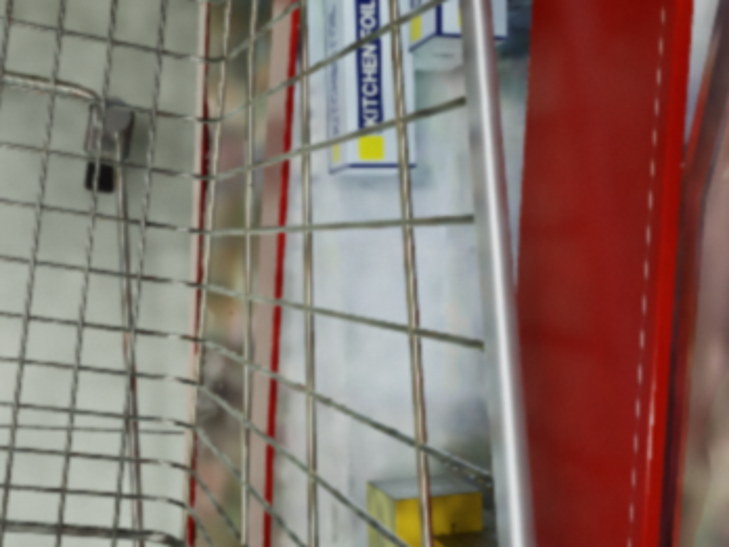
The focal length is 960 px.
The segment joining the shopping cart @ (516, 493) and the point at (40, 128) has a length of 0.731 metres.
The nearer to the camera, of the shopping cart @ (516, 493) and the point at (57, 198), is the shopping cart @ (516, 493).
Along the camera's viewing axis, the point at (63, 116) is 0.848 metres out.
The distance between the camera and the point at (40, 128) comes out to 0.842 metres.
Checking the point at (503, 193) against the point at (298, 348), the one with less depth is the point at (503, 193).
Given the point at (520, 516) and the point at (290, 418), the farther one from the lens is the point at (290, 418).
